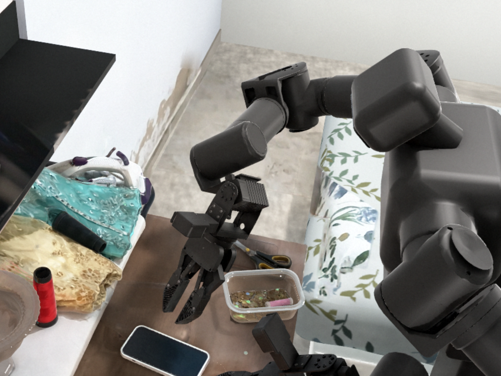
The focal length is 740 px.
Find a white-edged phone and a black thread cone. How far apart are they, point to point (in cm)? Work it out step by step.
White-edged phone: at (158, 349), depth ≈ 140.3 cm
Black thread cone: at (95, 244), depth ≈ 148.5 cm
Offset in the image plane ≈ 23.4 cm
Depth offset = 148.5 - 140.3 = 8.2 cm
Straight-line distance = √(offset in the image plane² + depth offset²) = √(23.4² + 8.2²) = 24.8 cm
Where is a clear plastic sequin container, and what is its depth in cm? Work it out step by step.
Location: (266, 281)
Opposite edges: (225, 297), (303, 293)
Apparent span = √((303 - 225)² + (297 - 293)²) = 78 px
Physical span ≈ 15.9 cm
Distance from the camera = focal length · physical span / apparent span = 740 · 15.9 / 78 = 150.8 cm
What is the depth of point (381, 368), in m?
1.009
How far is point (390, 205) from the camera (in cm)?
104.3
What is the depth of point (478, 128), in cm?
109.4
